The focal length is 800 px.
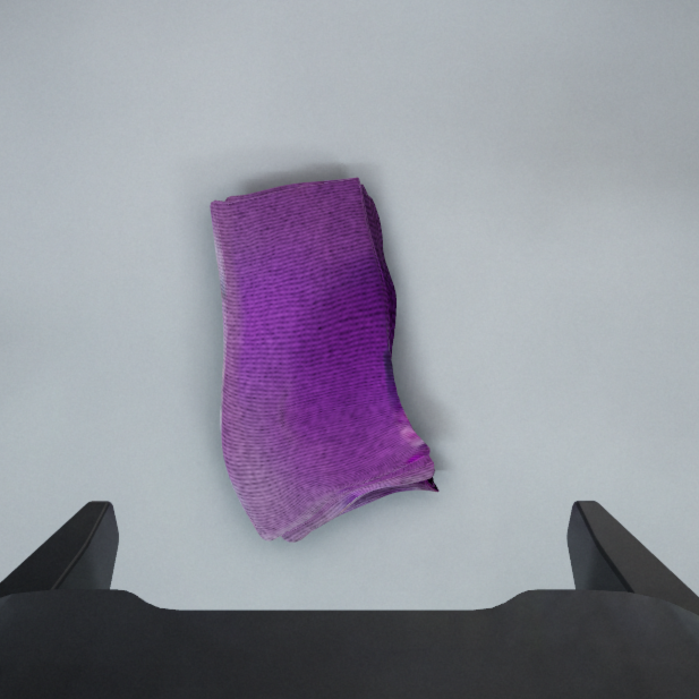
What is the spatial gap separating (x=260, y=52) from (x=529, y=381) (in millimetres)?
197

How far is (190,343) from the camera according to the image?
362mm

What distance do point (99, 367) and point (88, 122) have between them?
11.3 centimetres

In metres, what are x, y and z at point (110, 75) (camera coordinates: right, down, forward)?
(-0.111, -0.127, 0.369)

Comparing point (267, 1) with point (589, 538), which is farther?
point (267, 1)

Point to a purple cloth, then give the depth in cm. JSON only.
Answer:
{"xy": [327, 438], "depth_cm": 33.7}

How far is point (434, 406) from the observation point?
0.364 meters

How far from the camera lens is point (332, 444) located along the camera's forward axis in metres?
0.337

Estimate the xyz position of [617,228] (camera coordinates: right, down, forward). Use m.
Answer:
(0.125, -0.056, 0.372)

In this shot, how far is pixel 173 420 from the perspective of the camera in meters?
0.360

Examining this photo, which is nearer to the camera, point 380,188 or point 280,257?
point 280,257

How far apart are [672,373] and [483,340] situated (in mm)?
89

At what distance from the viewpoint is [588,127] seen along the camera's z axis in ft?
1.229

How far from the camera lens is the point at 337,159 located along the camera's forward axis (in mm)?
370

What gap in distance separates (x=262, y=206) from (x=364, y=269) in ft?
0.167

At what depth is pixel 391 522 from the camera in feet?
1.180

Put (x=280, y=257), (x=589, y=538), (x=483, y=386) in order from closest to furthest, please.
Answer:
(x=589, y=538)
(x=280, y=257)
(x=483, y=386)

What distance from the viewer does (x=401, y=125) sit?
37.2cm
